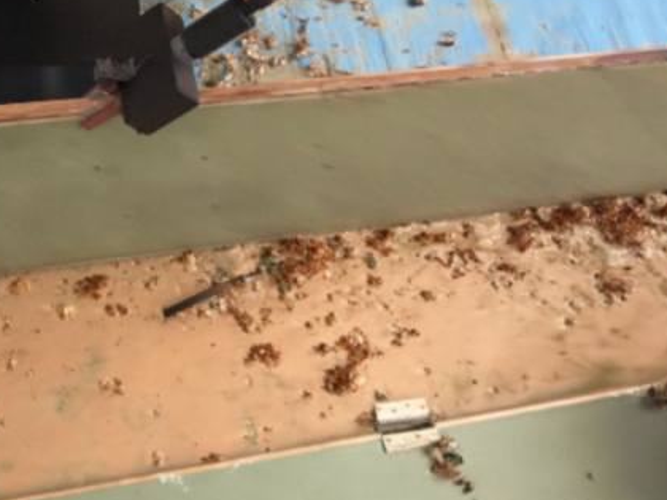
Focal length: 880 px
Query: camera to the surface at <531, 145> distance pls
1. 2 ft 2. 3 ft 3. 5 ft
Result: 3
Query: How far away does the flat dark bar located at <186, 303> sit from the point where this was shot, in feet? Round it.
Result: 5 ft.
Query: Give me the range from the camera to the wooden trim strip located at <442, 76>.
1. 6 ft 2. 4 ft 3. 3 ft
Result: 2
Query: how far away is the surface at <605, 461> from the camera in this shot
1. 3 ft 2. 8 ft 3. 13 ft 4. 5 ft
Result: 4
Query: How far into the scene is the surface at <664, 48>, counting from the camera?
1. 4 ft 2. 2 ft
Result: 1
